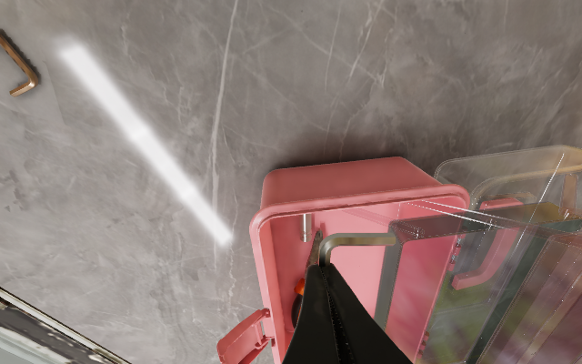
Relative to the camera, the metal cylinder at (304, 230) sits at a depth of 24.7 centimeters.
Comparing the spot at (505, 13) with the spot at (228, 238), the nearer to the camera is the spot at (505, 13).
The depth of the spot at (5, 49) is 16.2 centimeters.
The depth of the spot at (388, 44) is 18.8 centimeters.
